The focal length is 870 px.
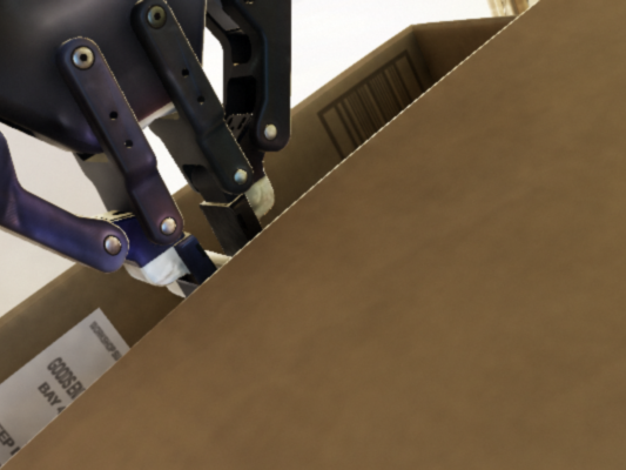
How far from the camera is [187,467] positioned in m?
0.192

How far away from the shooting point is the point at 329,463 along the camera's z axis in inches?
7.13

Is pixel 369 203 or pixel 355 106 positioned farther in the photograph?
pixel 355 106

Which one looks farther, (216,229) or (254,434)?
(216,229)

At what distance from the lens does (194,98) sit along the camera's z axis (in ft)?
0.857

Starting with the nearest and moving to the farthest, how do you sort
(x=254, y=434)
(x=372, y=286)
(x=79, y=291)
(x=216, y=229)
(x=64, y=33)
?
(x=254, y=434) → (x=372, y=286) → (x=64, y=33) → (x=216, y=229) → (x=79, y=291)

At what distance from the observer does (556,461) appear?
0.167 metres

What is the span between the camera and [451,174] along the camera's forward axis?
0.242 meters

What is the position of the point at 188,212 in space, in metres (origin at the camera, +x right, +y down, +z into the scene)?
(-0.063, -0.012, 0.442)

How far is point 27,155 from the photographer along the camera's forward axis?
5.546ft

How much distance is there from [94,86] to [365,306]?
0.323ft

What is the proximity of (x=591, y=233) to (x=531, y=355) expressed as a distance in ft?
0.132

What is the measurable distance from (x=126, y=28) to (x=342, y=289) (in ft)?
0.333

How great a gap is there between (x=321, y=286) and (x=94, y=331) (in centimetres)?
22.3

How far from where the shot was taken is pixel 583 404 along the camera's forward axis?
17.5 centimetres

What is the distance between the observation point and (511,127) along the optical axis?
9.91 inches

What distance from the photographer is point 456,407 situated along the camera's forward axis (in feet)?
0.599

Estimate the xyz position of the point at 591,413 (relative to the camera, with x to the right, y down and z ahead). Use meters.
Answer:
(0.055, 0.035, 0.173)

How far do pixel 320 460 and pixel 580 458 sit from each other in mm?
52

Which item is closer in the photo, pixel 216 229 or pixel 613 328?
pixel 613 328

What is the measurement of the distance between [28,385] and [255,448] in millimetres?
242

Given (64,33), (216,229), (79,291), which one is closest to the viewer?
(64,33)

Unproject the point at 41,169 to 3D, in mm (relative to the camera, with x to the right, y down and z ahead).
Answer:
(-530, -127, 1710)
